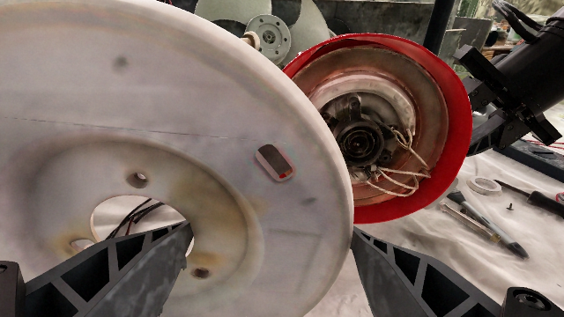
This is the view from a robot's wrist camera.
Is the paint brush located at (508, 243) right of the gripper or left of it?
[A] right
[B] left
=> A
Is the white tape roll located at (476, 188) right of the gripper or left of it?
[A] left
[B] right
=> B
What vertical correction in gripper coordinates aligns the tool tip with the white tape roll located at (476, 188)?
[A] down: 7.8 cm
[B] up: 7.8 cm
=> A
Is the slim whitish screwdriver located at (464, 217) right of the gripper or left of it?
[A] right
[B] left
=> A
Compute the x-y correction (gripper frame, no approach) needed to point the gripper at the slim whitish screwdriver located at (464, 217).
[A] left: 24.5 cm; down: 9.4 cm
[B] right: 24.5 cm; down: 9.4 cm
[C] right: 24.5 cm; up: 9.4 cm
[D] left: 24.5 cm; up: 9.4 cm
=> B
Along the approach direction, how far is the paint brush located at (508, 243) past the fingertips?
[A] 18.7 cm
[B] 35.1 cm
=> A
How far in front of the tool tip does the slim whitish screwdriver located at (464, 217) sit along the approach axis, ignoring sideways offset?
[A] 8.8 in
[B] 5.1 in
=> A
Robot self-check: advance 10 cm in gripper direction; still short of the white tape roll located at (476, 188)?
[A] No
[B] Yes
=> B
